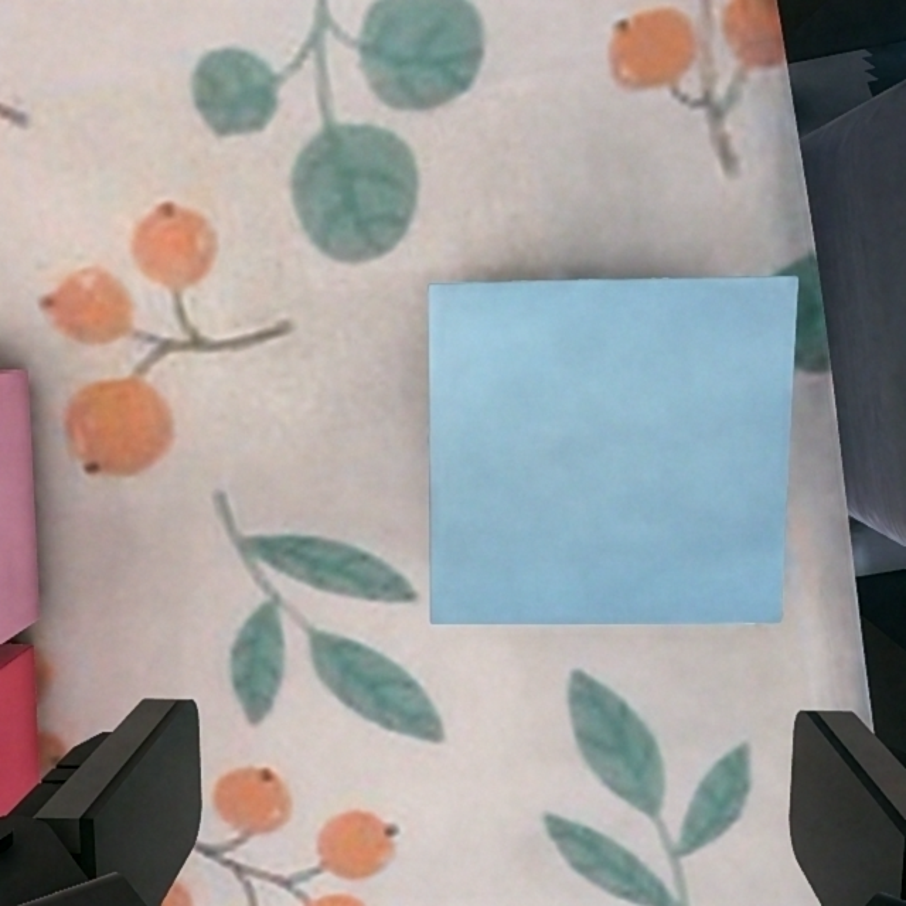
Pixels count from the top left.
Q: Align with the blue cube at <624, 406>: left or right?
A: Right
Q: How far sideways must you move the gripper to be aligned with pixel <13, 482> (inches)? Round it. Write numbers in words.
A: Left by five inches
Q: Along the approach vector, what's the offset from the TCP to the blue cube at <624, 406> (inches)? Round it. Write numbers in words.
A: Two inches
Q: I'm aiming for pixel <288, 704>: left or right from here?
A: Left
